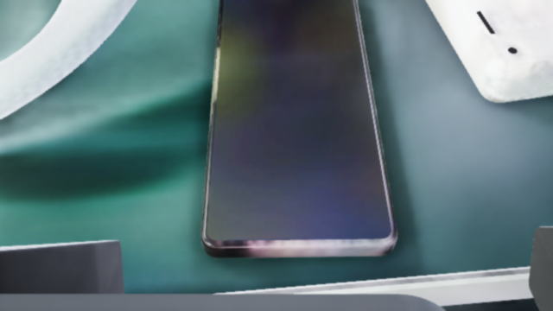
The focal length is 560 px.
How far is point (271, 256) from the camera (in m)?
0.201
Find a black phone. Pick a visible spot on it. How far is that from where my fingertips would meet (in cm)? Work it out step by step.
Where the fingertips would meet: at (326, 263), depth ~ 12.2 cm
Black phone: at (311, 130), depth ~ 22.9 cm
Ahead = object depth - fingertip depth = 22.9 - 12.2 = 10.7 cm
Right of the fingertips ~ 0.3 cm
Down from the fingertips ~ -3.4 cm
Straight-line distance = sqrt(ahead**2 + right**2 + down**2) = sqrt(10.7**2 + 0.3**2 + (-3.4)**2) = 11.2 cm
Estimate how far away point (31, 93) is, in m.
0.229
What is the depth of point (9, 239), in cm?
20.9
